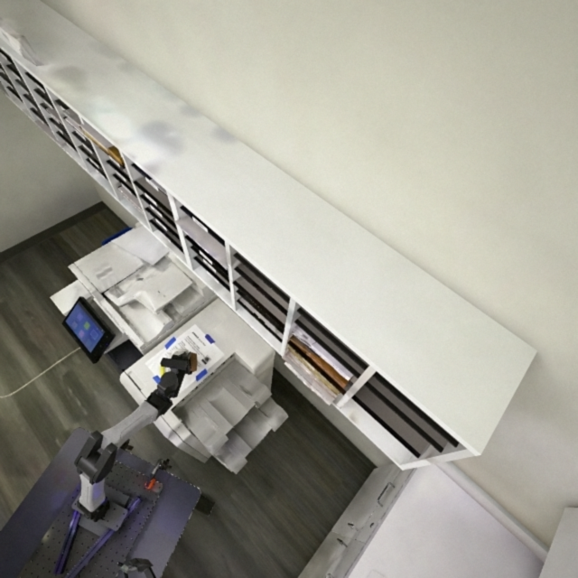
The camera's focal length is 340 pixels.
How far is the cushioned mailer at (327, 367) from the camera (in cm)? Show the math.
Real size ≈ 18.2 cm
Endpoints: (298, 347), (348, 382)
Size in pixels = √((348 - 298)² + (382 - 347)²) = 61 px
Distance = focal length × real size / size in pixels = 340 × 18.2 / 61 = 101.4 cm
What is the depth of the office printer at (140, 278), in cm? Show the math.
Real size ≈ 53.2 cm
Endpoints: (108, 242), (178, 322)
Size in pixels = √((178 - 108)² + (322 - 242)²) = 106 px
Distance = focal length × real size / size in pixels = 340 × 53.2 / 106 = 170.6 cm
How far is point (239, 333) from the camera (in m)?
1.61
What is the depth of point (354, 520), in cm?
172.3
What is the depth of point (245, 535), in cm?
200.7
